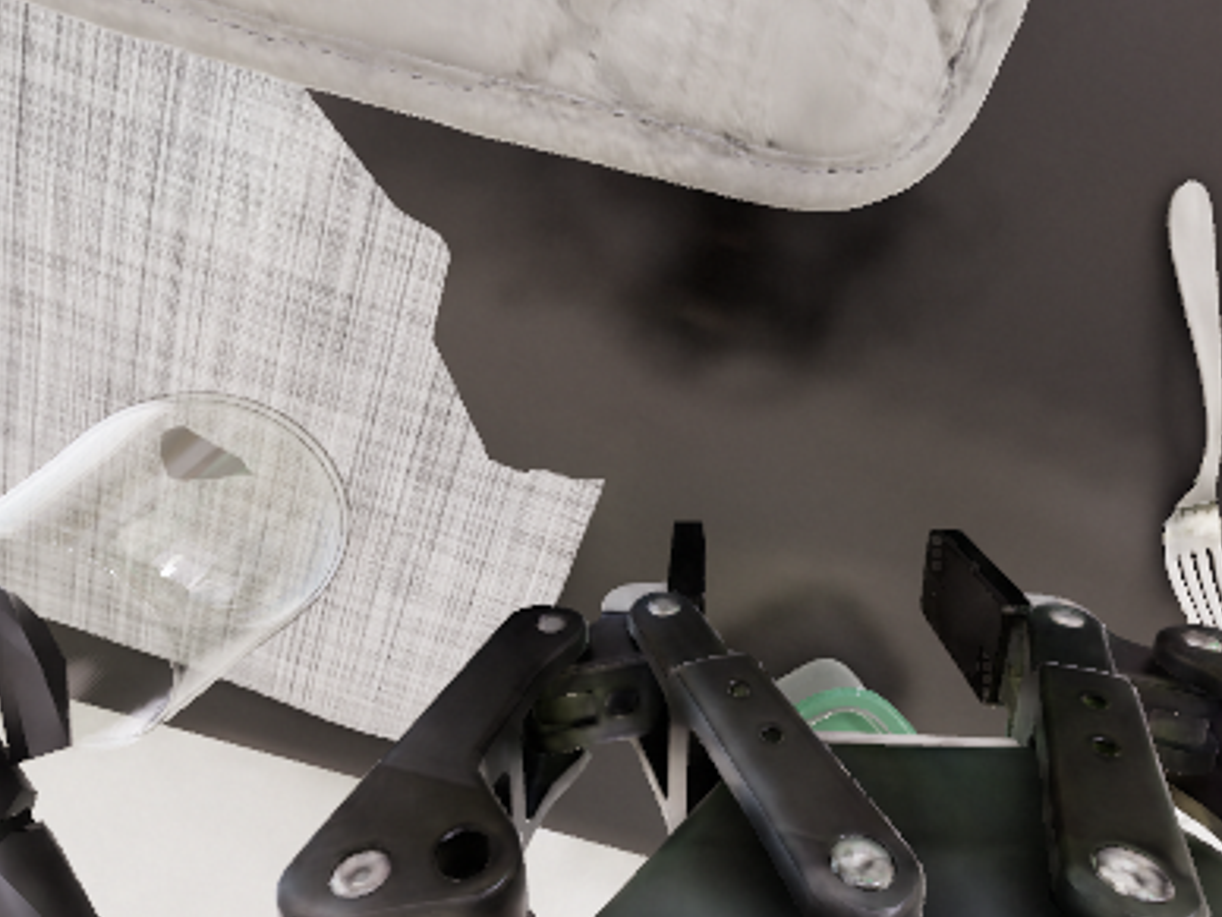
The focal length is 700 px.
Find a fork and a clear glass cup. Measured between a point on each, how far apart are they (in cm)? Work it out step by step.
Fork: at (1195, 259), depth ≈ 23.9 cm
Clear glass cup: at (159, 508), depth ≈ 18.8 cm
Offset across the image ≈ 32.9 cm
Depth offset = 23.9 − 18.8 = 5.1 cm
Total distance = √(offset across the image² + depth offset²) = √(32.9² + 5.1²) = 33.3 cm
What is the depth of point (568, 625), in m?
0.11
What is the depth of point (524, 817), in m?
0.10
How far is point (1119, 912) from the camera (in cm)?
6.2
